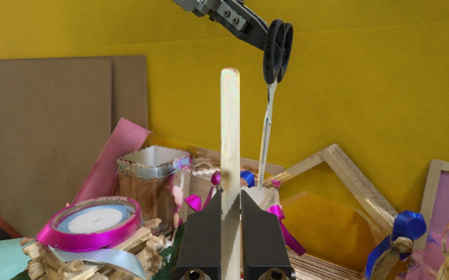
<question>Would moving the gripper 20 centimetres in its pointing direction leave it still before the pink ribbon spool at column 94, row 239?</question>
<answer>no</answer>
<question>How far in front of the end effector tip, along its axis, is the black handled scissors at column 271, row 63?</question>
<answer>The black handled scissors at column 271, row 63 are 9.6 centimetres ahead.</answer>
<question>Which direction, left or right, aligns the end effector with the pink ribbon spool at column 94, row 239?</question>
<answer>Hmm, left.</answer>
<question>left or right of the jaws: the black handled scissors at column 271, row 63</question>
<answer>Right, I think.</answer>
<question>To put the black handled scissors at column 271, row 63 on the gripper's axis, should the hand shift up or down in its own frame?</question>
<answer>It's up in the gripper's frame.</answer>
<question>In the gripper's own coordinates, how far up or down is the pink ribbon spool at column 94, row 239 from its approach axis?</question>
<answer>Shift 12.3 centimetres down.</answer>
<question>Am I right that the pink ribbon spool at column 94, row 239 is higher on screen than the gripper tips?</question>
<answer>No.</answer>
